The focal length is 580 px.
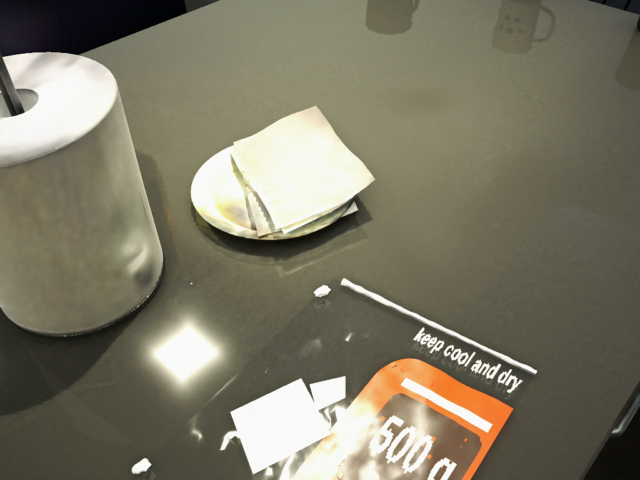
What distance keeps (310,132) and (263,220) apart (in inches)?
6.39

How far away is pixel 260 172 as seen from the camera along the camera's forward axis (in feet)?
2.33

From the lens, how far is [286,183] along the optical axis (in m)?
0.68

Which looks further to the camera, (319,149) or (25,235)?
(319,149)

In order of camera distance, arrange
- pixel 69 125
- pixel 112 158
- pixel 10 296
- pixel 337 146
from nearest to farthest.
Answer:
pixel 69 125
pixel 112 158
pixel 10 296
pixel 337 146

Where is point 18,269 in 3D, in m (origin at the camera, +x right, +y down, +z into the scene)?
(-0.258, 0.025, 0.497)

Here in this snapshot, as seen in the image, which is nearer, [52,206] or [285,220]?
[52,206]

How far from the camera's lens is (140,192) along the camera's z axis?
54.8 centimetres

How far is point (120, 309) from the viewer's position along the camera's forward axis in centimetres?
57.1

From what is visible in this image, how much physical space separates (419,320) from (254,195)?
248 mm

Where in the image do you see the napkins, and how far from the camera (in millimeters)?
(320, 176), 687 millimeters

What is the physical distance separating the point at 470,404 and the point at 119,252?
1.126 feet

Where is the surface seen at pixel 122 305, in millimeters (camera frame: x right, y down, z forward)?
(-194, 65, 569)

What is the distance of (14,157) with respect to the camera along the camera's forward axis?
1.401 feet

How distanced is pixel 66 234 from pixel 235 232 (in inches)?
7.88

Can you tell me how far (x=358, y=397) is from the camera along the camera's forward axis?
511mm

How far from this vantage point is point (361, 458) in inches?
18.60

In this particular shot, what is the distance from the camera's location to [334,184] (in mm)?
675
